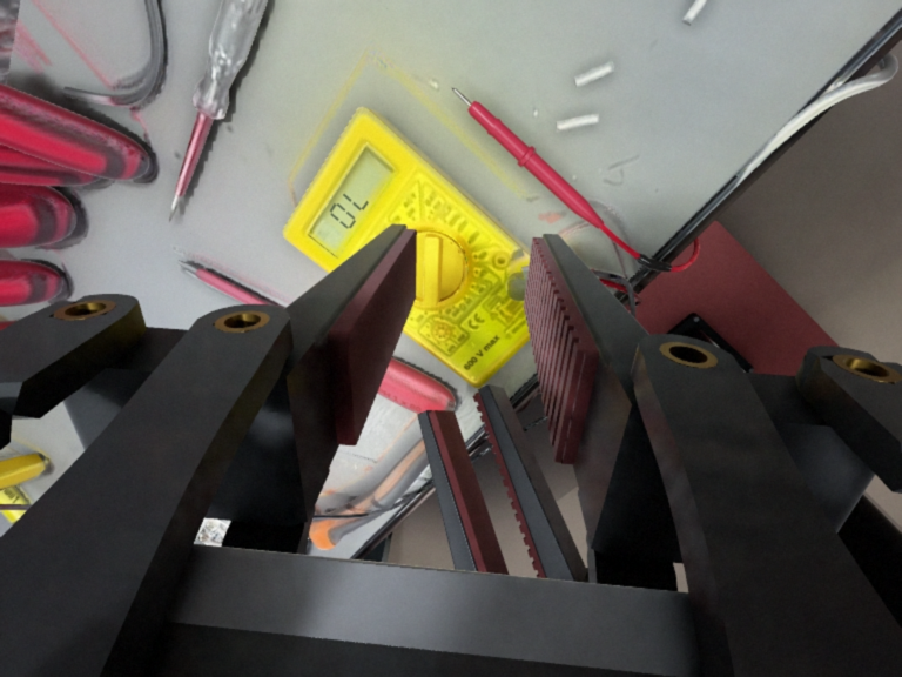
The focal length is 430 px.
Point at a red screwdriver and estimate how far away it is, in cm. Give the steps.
Location: (24, 282)
Opposite edges: (31, 262), (31, 304)
Size in the image = 304 - 262 = 42 px
Real size ~ 2.3 cm
Distance from the camera = focal length * real size / size in the image = 430 * 2.3 / 42 = 23.5 cm
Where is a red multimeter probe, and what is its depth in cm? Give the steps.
Location: (557, 186)
Opposite edges: (472, 102), (598, 229)
Size in the image = sqrt((598 - 472)**2 + (229 - 102)**2) = 179 px
Real size ~ 8.1 cm
Distance from the camera = focal length * real size / size in the image = 430 * 8.1 / 179 = 19.5 cm
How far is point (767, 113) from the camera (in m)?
0.183
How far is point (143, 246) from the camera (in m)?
0.236
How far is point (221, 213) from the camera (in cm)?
22.4
